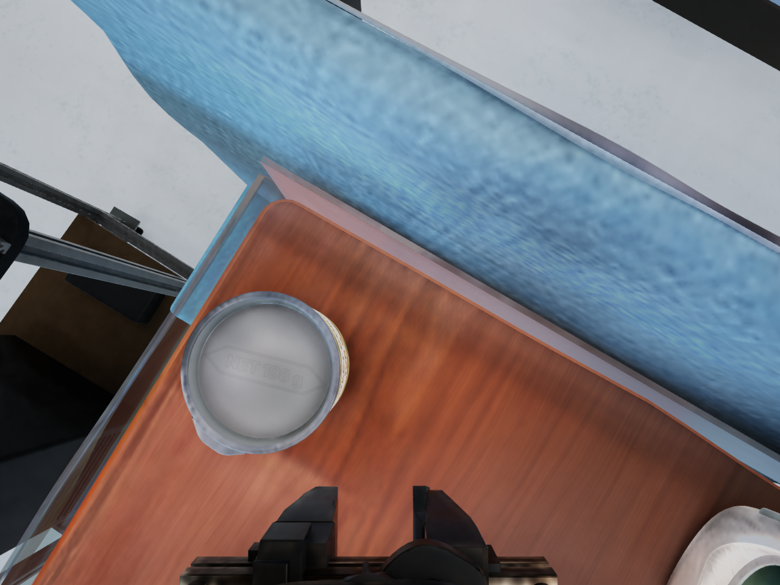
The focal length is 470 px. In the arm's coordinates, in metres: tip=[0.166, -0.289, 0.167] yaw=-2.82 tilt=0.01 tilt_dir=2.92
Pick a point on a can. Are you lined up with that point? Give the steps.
Can: pixel (237, 366)
Going straight down, the gripper lands at: (379, 471)
Offset right in the image ≈ -0.059 m
Offset up in the image ≈ 0.056 m
Image right, in the arm's axes = (cos(yaw), sin(yaw)) = (cos(-2.82), sin(-2.82)) = (-0.949, -0.316)
Image up, in the arm's axes = (-sin(yaw), cos(yaw)) = (0.316, -0.949)
Move = offset right · image right + offset up · image up = -0.059 · (-0.949, -0.316) + 0.056 · (0.316, -0.949) = (0.074, -0.034) m
Goal = tip + move = (0.166, -0.289) + (0.074, -0.034) = (0.240, -0.323) m
Length of the move = √(0.074² + (-0.034)²) = 0.081 m
Lined up (within 0.02 m)? 0.081 ≥ 0.02, so no
